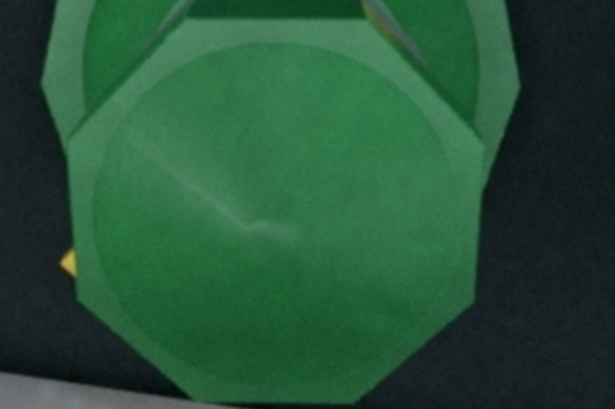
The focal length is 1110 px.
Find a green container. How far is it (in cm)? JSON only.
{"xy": [304, 127], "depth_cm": 15.7}
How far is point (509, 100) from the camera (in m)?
0.254
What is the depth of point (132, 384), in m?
0.289
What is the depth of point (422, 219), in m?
0.165
